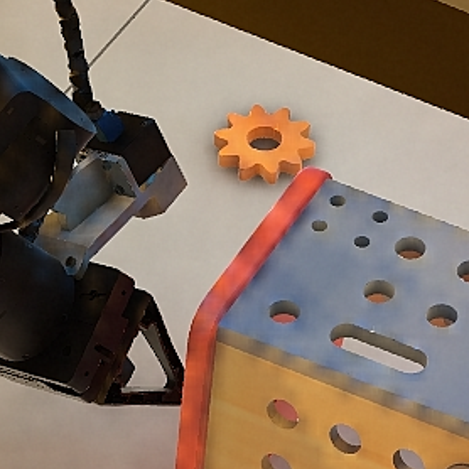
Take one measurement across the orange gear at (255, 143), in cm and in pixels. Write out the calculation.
Physical size ≈ 5.6 cm
Opposite edges: (214, 138), (313, 150)
Size in pixels = sqrt((313 - 214)^2 + (150 - 138)^2) = 100 px
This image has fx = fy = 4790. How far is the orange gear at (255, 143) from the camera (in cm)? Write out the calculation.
Depth = focal length * physical size / size in pixels = 4790 * 5.6 / 100 = 268.2 cm
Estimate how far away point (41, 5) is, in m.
2.751
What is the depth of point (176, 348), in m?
2.557
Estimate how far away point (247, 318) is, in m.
2.357
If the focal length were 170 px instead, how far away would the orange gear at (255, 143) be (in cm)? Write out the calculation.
Depth = focal length * physical size / size in pixels = 170 * 5.6 / 100 = 9.5 cm
